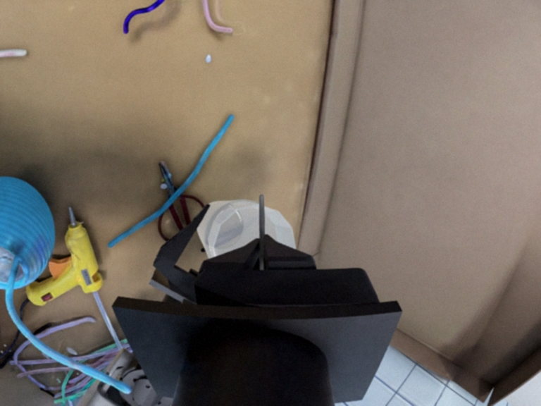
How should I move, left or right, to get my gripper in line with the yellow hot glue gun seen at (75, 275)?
Left

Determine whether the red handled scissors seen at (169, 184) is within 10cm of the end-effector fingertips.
No

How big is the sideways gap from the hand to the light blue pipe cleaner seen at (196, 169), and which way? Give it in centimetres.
Left 8.9cm

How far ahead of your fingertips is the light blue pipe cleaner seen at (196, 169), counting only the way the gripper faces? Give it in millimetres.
174mm

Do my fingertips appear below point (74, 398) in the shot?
No

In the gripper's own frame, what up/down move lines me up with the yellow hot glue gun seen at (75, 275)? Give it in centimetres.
Down 8.6cm

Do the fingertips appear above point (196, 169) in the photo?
No

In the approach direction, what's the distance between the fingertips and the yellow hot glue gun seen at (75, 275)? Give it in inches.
2.1in

